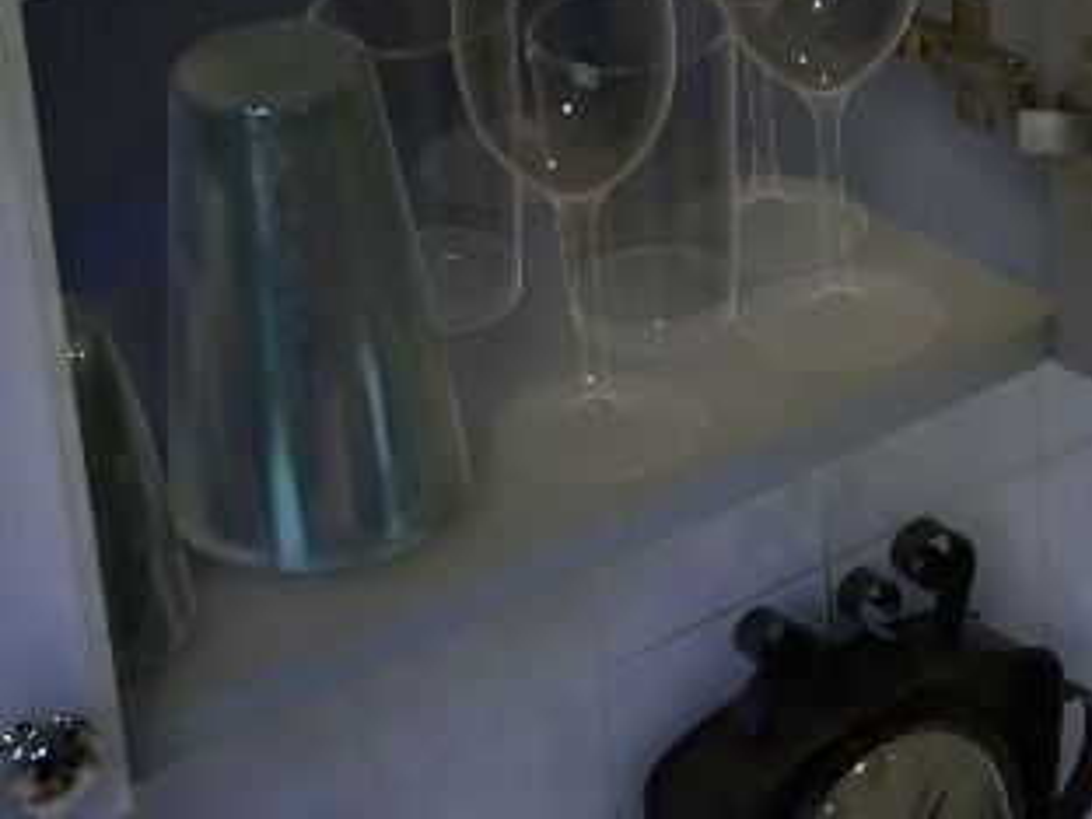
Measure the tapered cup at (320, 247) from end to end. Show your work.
Actual size ≈ 16.2 cm
Opposite edges: (320, 25), (320, 570)
Apparent size = 570 - 25 = 545 px
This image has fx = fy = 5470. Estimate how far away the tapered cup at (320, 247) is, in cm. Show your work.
Distance from the camera = focal length * actual size / apparent size = 5470 * 16.2 / 545 = 162.6 cm
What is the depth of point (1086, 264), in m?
1.73
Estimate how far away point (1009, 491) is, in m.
2.21
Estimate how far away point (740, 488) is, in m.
1.68
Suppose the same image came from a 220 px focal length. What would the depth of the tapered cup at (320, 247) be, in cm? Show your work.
Distance from the camera = focal length * actual size / apparent size = 220 * 16.2 / 545 = 6.5 cm
